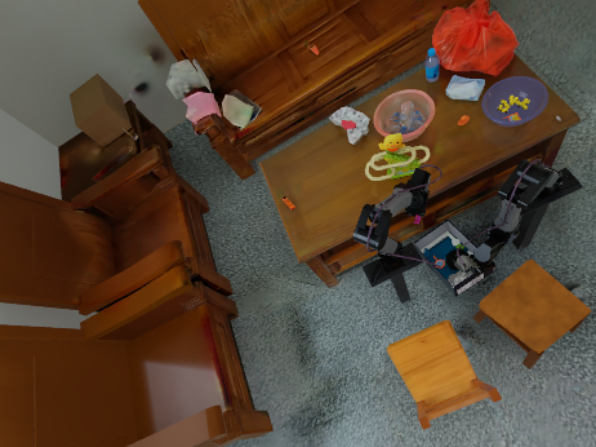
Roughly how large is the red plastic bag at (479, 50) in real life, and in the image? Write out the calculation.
Real size ~ 36.4 cm
Edge pixels: (446, 10), (499, 74)
Size in pixels = sqrt((499 - 446)**2 + (74 - 10)**2) = 83 px
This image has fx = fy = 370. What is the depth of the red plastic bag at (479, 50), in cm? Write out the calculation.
Depth = focal length * real size / size in pixels = 370 * 36.4 / 83 = 162.3 cm
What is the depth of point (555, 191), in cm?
138.8
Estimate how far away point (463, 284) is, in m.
1.53
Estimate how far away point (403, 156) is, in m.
1.57
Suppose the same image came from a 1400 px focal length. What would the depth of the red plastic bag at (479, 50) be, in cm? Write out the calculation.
Depth = focal length * real size / size in pixels = 1400 * 36.4 / 83 = 614.0 cm
